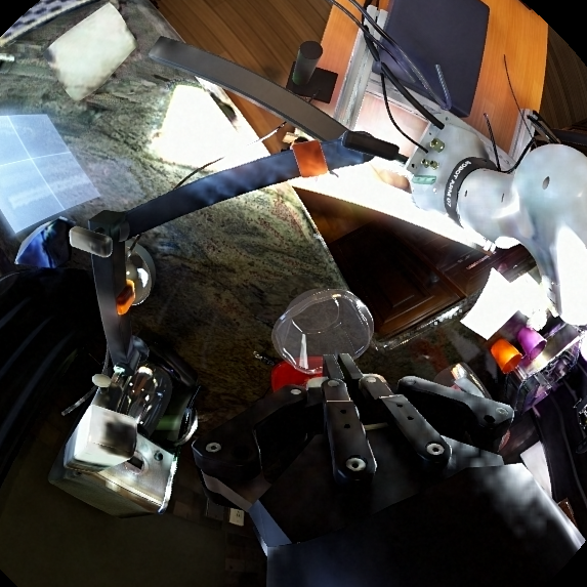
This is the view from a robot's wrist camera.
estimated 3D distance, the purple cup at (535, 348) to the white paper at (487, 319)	274 mm
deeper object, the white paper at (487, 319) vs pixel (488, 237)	The white paper at (487, 319)
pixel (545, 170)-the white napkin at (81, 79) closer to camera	Pixel (545, 170)
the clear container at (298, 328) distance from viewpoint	547 mm
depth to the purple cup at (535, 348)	587 mm
